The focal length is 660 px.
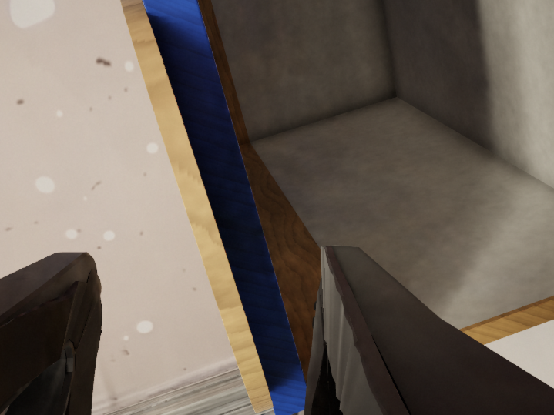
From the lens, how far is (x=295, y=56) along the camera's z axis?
1.316 feet

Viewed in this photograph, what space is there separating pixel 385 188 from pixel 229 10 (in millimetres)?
149

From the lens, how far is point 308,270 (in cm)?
26.3

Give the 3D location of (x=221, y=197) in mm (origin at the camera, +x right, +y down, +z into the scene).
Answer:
(-14, -3, 172)

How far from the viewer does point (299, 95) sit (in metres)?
0.411

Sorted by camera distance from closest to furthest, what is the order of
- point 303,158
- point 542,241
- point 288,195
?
point 542,241 → point 288,195 → point 303,158

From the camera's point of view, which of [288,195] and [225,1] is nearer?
[288,195]

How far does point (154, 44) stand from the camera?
0.466ft

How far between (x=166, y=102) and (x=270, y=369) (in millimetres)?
95

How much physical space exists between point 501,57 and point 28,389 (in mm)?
253

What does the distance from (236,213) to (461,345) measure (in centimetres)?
12.3

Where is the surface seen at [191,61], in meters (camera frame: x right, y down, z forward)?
(-0.020, -0.035, 0.157)

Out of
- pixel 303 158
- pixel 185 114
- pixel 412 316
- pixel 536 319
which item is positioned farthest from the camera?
pixel 303 158

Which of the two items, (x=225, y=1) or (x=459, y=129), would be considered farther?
(x=225, y=1)

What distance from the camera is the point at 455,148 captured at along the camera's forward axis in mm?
334

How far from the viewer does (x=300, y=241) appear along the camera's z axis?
0.286m

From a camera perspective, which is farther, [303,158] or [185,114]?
[303,158]

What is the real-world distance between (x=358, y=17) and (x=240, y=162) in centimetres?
26.1

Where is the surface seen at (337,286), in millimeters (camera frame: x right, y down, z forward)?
(6, 8, 64)

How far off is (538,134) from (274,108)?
0.179 m

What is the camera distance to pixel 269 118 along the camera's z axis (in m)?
0.412

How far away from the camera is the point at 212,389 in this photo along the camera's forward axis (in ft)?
1.844

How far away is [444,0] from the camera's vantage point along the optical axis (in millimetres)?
319
